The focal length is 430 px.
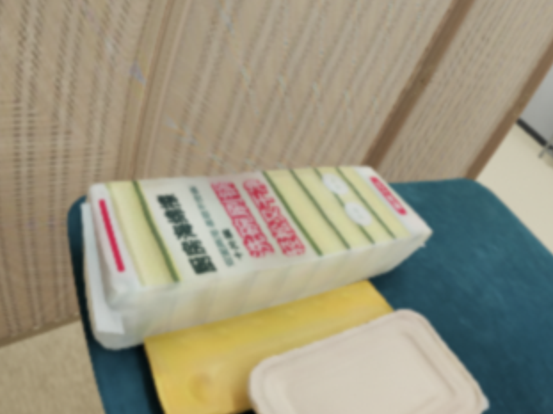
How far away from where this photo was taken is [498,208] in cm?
68.4

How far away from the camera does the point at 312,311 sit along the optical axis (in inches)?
14.35

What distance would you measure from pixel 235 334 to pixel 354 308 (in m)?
0.120

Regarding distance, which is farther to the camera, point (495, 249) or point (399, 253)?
point (495, 249)

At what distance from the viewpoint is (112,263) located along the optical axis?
0.262 meters

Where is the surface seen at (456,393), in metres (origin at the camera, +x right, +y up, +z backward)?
(0.145, -0.162, -0.320)

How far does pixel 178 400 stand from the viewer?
265mm

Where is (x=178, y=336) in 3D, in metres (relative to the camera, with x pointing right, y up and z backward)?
(-0.072, -0.095, -0.302)

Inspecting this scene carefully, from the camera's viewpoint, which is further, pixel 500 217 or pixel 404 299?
pixel 500 217

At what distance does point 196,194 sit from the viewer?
33.6 centimetres

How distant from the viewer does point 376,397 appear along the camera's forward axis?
0.300 m

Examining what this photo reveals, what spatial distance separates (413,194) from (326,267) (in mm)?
311

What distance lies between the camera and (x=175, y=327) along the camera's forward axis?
0.306 m

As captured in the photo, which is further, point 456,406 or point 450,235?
point 450,235

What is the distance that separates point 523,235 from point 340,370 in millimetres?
501

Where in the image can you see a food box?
[356,391]

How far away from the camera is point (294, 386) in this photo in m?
0.288
